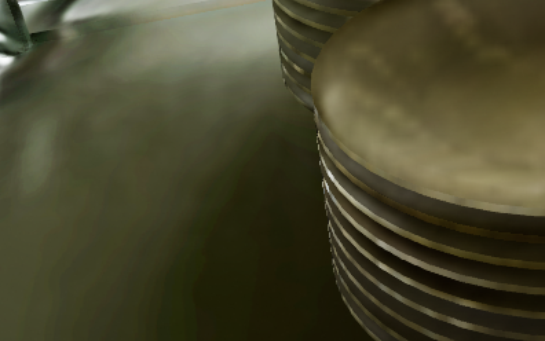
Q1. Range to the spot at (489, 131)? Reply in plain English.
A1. Looking through the camera, the spot at (489, 131) is about 278 millimetres away.

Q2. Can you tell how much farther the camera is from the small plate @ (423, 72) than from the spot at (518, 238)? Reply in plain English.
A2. Seen from the camera, the small plate @ (423, 72) lies further off than the spot at (518, 238) by about 71 millimetres.

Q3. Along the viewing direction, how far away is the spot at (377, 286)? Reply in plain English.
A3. The depth at the spot at (377, 286) is 288 millimetres.

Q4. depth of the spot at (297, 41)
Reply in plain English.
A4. The spot at (297, 41) sits 401 millimetres from the camera.

